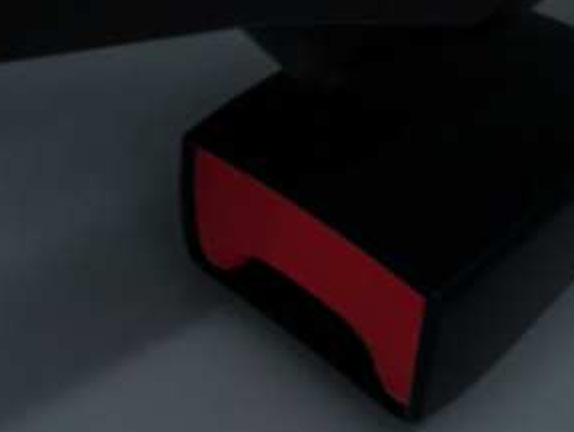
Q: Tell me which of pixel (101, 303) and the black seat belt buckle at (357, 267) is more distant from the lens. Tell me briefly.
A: Probably pixel (101, 303).
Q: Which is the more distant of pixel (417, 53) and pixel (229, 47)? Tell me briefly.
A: pixel (229, 47)
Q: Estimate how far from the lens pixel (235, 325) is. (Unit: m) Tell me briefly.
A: It's about 0.160 meters away.
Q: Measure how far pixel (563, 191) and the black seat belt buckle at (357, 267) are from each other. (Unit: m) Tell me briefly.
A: I'd say 0.030 meters.
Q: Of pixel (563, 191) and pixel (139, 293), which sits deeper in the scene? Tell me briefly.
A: pixel (139, 293)
